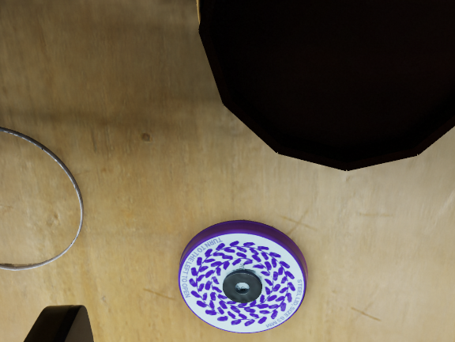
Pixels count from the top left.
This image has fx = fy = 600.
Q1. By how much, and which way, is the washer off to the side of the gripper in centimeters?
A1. The lateral shift required before the jaws line up with the washer is 3.2 centimetres left.

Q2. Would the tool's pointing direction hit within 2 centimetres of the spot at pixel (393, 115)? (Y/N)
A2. N

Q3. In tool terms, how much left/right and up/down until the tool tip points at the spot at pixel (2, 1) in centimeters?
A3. Relative to where the gripper currently aims, the spot at pixel (2, 1) lies 11.8 centimetres left and 3.6 centimetres up.

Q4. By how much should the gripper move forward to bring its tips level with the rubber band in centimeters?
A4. The fingertips would come level with the rubber band after a forward move of 14.9 centimetres.

